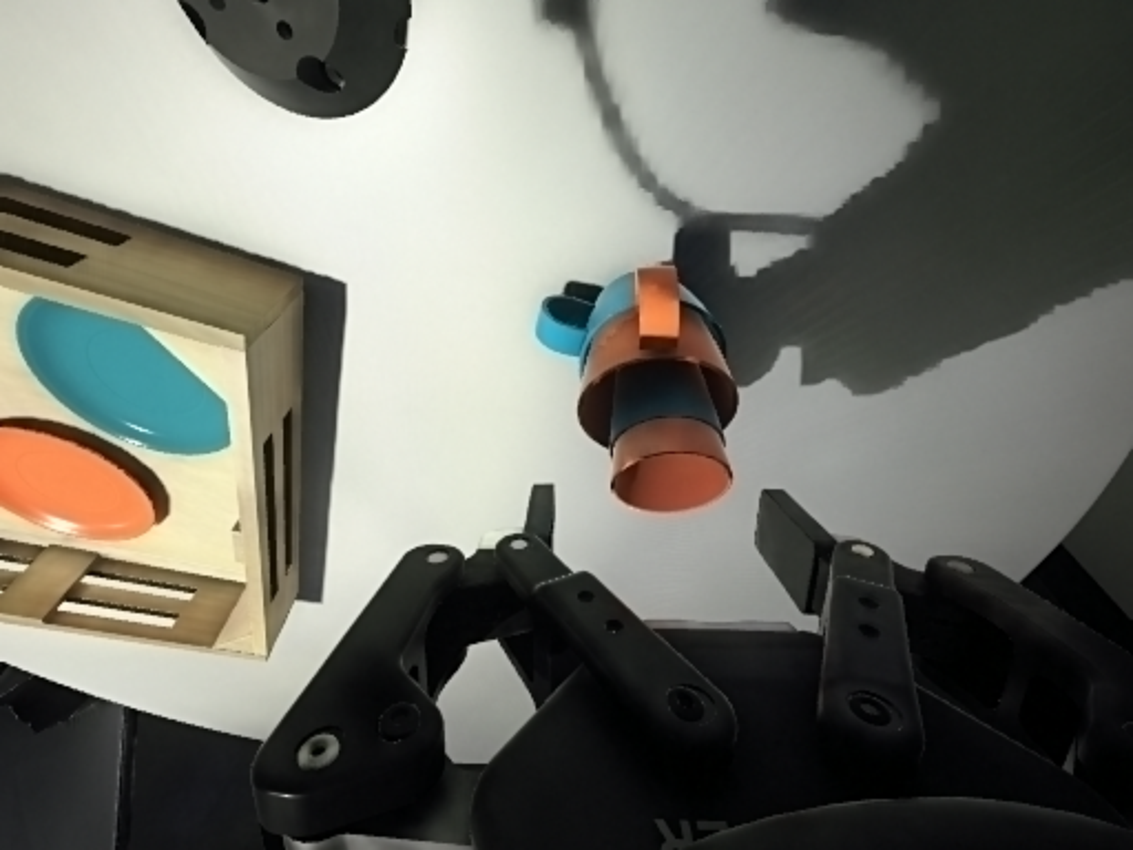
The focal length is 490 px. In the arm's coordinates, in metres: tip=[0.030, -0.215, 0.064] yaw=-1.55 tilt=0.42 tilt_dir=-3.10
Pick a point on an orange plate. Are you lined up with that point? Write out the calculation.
Orange plate: at (47, 468)
Where the gripper would land: (640, 425)
Gap right in the picture ≈ -0.335 m
Gap up in the picture ≈ -0.080 m
Picture right, in the arm's axes = (cos(yaw), sin(yaw)) = (cos(-1.55), sin(-1.55)) = (0.021, -1.000)
Picture up, in the arm's axes = (-sin(yaw), cos(yaw)) = (1.000, 0.021)
Move = gap right · picture right + gap up · picture up = -0.335 · (0.021, -1.000) + (-0.080) · (1.000, 0.021) = (-0.087, 0.333) m
New position = tip + move = (0.030, -0.215) + (-0.087, 0.333) = (-0.057, 0.118) m
Distance to move = √((-0.087)² + 0.333²) = 0.344 m
Lined up (within 0.02 m)? 0.344 ≥ 0.02, so no
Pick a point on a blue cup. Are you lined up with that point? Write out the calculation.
Blue cup: at (578, 333)
Where the gripper would land: (640, 425)
Gap right in the picture ≈ -0.026 m
Gap up in the picture ≈ 0.035 m
Picture right, in the arm's axes = (cos(yaw), sin(yaw)) = (cos(-1.55), sin(-1.55)) = (0.021, -1.000)
Picture up, in the arm's axes = (-sin(yaw), cos(yaw)) = (1.000, 0.021)
Move = gap right · picture right + gap up · picture up = -0.026 · (0.021, -1.000) + 0.035 · (1.000, 0.021) = (0.034, 0.027) m
New position = tip + move = (0.030, -0.215) + (0.034, 0.027) = (0.064, -0.188) m
Distance to move = √(0.034² + 0.027²) = 0.043 m
Lined up (within 0.02 m)? 0.043 ≥ 0.02, so no
